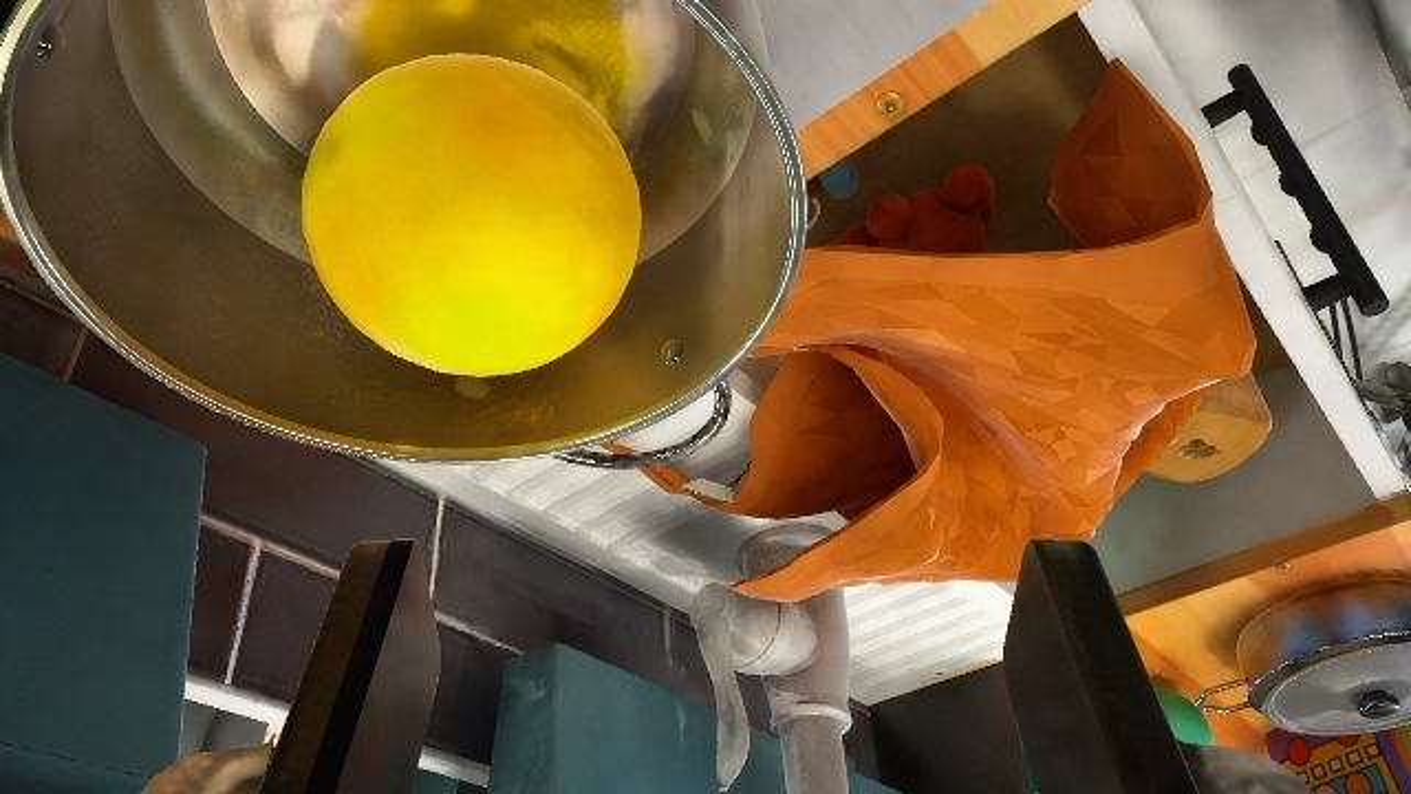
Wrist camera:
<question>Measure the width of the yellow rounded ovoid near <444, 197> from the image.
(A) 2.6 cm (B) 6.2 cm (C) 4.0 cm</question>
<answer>(B)</answer>
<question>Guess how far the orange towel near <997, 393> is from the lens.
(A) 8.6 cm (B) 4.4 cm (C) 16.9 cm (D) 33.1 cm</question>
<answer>(D)</answer>
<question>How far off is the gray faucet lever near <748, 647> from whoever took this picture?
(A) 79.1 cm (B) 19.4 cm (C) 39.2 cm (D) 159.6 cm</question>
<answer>(C)</answer>
